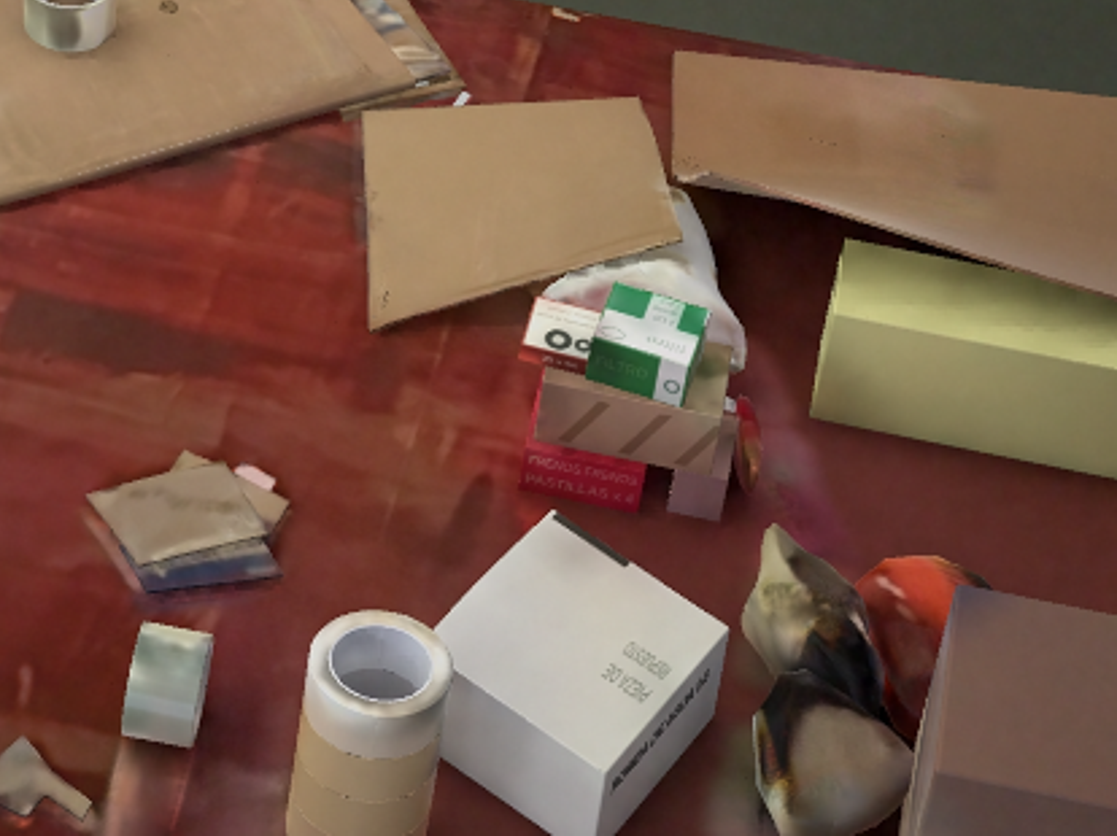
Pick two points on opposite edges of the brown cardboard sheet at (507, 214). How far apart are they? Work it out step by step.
Real size ≈ 27.3 cm
Endpoints: (366, 221), (674, 207)
Size in the image = √((674 − 366)² + (221 − 207)²) = 308 px
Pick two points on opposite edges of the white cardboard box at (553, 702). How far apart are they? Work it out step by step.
Real size ≈ 21.7 cm
Endpoints: (491, 791), (644, 572)
Size in the image = √((644 − 491)² + (791 − 572)²) = 267 px
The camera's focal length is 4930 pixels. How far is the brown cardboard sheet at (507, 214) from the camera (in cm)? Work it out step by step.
Depth = focal length × real size ÷ size in the image = 4930 × 27.3 ÷ 308 = 437.0 cm
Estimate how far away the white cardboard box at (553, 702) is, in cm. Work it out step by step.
Depth = focal length × real size ÷ size in the image = 4930 × 21.7 ÷ 267 = 400.7 cm
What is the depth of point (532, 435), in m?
4.126
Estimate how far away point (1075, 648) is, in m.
3.737
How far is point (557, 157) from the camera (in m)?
4.435
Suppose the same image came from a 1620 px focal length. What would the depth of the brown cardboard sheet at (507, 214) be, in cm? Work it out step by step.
Depth = focal length × real size ÷ size in the image = 1620 × 27.3 ÷ 308 = 143.6 cm
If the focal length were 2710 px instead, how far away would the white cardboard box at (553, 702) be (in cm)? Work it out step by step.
Depth = focal length × real size ÷ size in the image = 2710 × 21.7 ÷ 267 = 220.3 cm
